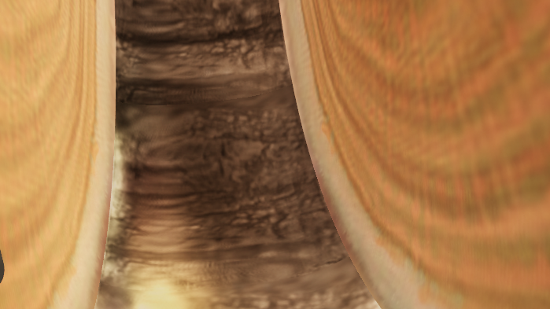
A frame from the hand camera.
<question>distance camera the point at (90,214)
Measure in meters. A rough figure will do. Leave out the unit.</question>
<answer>0.20</answer>
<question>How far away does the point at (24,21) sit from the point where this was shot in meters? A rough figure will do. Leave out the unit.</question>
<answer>0.16</answer>
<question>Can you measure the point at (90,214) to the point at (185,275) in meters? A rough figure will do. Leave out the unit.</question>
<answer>0.04</answer>
